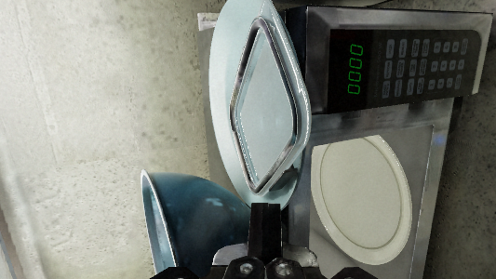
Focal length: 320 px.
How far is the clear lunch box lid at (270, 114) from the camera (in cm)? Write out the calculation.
Actual size ≈ 13.9 cm
Opposite edges: (249, 29), (287, 182)
Size in the image = √((287 − 249)² + (182 − 29)²) = 158 px
Distance from the camera = focal length × actual size ÷ size in the image = 320 × 13.9 ÷ 158 = 28.2 cm
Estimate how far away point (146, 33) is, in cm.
53.8
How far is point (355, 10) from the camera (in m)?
0.281
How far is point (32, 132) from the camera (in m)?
0.502
